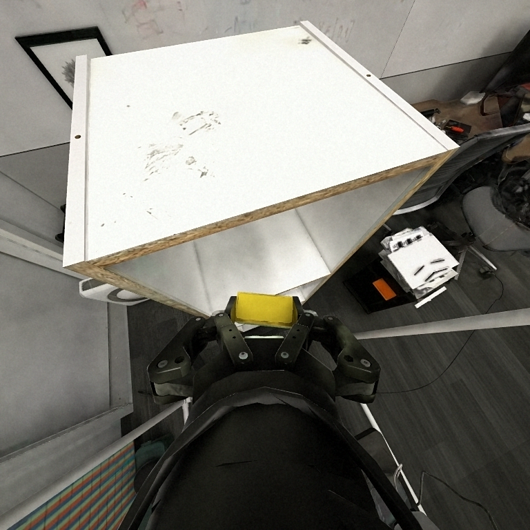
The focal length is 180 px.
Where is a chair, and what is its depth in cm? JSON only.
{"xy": [503, 231], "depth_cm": 120.3}
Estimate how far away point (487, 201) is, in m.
1.30
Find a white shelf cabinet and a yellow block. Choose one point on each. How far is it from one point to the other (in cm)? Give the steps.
White shelf cabinet: at (192, 143), depth ≈ 15.9 cm
Yellow block: at (272, 304), depth ≈ 19.3 cm
Gap across the image ≈ 16.5 cm
Depth gap = 19.3 - 15.9 = 3.4 cm
Straight-line distance = √(gap across the image² + depth gap²) = √(16.5² + 3.4²) = 16.8 cm
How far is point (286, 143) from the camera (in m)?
0.16
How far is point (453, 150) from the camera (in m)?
0.15
